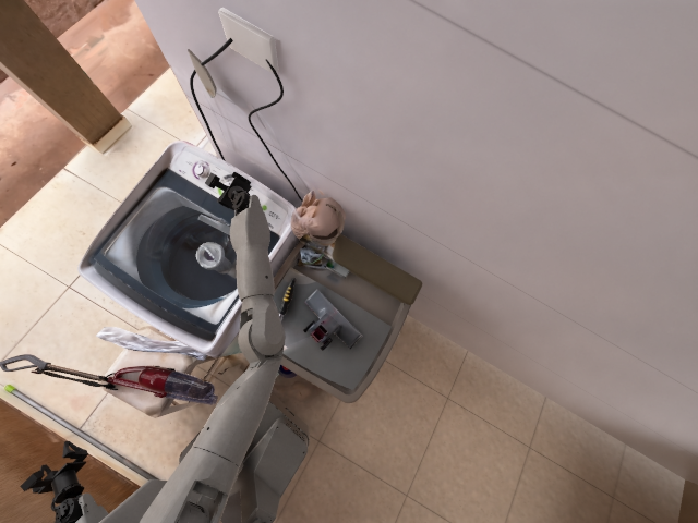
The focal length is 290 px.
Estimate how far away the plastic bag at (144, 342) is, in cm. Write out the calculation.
Real size: about 49.9 cm
Edge pixels: (98, 332), (206, 357)
Apparent size = sqrt((206 - 98)^2 + (357 - 332)^2) = 111 px
Distance from the camera = focal length * real size / apparent size = 290 * 49.9 / 111 = 130.4 cm
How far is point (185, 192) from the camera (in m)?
1.132
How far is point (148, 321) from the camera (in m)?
1.042
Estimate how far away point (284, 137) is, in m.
0.898
